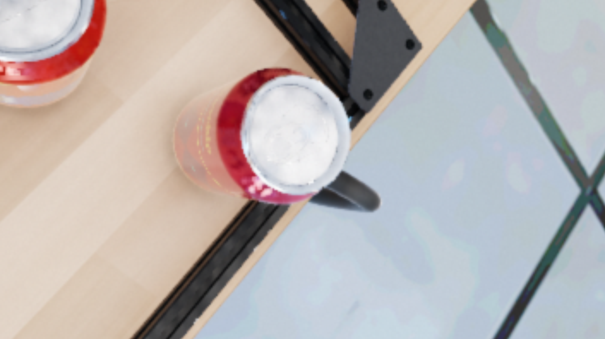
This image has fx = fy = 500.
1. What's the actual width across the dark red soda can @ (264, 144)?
63 millimetres
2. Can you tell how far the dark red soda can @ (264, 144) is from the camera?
227 millimetres
